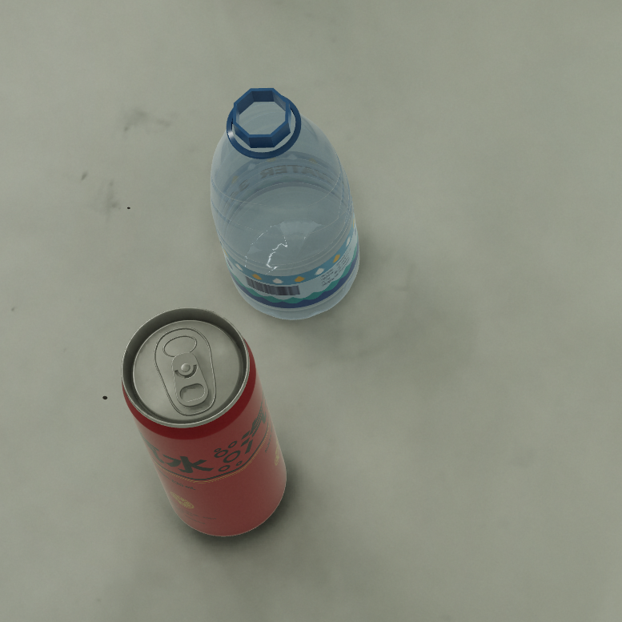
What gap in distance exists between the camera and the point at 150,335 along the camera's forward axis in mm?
996

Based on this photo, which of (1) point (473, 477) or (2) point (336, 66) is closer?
(1) point (473, 477)

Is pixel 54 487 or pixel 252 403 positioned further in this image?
pixel 54 487

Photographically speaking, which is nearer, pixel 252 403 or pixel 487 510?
pixel 252 403

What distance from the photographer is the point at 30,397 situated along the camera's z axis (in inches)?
45.13

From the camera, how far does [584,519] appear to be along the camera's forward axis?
1096 millimetres

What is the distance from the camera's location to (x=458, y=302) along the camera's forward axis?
114.6 cm

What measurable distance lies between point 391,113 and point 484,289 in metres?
0.109

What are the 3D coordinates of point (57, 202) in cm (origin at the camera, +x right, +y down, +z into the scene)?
(-12.7, -5.4, 118.8)

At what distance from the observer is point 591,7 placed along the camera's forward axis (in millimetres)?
1206

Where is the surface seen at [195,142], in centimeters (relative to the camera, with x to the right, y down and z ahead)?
(-5.8, -8.5, 119.5)

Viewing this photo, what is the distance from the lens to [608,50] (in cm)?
119.5

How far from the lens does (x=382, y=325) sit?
3.756ft

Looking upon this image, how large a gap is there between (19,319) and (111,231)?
0.064 m

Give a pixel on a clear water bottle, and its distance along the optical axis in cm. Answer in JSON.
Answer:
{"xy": [268, 194], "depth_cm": 103.9}

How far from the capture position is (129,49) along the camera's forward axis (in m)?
1.221

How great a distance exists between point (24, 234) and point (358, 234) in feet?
0.549

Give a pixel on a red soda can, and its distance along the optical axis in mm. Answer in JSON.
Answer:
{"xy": [202, 436], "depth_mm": 982}

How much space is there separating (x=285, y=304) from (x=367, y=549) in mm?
122
